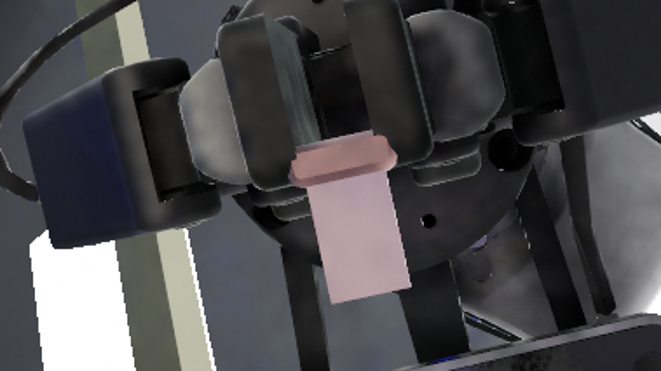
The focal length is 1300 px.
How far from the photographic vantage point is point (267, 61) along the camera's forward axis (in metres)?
0.160

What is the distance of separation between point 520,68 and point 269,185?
5.6cm

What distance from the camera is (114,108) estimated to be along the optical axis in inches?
8.16

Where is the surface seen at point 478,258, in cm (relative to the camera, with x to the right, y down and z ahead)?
(4.0, 2.0, 35.1)

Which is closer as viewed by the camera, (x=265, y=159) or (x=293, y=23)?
(x=265, y=159)

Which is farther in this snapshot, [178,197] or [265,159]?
[178,197]

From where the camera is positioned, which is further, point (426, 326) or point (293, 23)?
point (426, 326)

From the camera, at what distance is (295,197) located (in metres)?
0.201

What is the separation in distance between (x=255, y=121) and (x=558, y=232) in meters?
0.199

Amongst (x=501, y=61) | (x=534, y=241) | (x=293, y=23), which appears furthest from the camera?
(x=534, y=241)

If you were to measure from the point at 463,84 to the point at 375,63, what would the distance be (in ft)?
0.099

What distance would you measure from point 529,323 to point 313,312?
59mm

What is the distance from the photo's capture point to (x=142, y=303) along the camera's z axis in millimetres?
1237

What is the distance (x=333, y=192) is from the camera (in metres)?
0.161

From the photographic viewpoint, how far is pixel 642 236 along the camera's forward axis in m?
0.344

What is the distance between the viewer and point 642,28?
22.0 cm

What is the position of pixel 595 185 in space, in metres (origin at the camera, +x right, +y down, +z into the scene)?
(0.071, 0.000, 0.345)

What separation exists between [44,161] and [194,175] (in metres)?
0.051

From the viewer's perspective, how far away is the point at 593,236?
1.007ft

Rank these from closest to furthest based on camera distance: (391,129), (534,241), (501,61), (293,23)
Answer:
(391,129), (501,61), (293,23), (534,241)

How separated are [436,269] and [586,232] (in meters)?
0.045

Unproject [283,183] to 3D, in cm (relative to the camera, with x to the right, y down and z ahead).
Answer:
(-0.6, 0.0, 16.3)

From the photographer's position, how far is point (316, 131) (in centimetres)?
19.4
